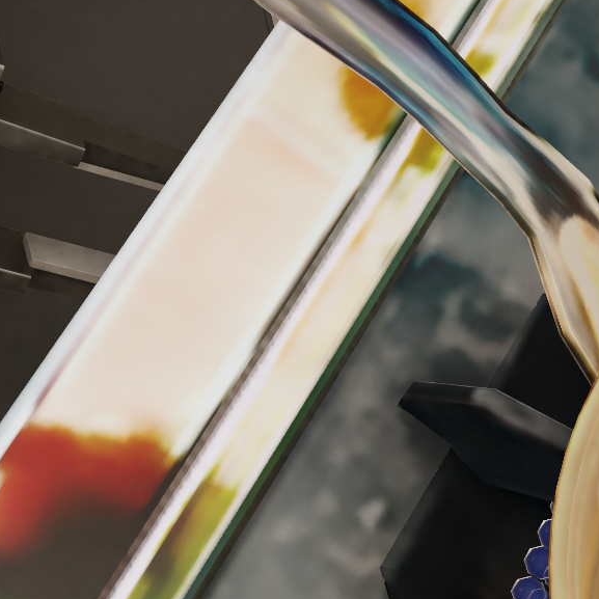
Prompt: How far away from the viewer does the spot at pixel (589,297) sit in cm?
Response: 51.1 centimetres

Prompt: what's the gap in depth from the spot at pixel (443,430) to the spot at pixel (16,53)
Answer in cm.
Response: 53.9 centimetres

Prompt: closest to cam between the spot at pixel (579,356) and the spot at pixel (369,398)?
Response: the spot at pixel (579,356)

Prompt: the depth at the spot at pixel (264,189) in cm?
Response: 63.2 centimetres

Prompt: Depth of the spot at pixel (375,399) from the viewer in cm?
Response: 58.9 centimetres

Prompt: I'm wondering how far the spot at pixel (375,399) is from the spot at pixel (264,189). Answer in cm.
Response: 7.6 centimetres

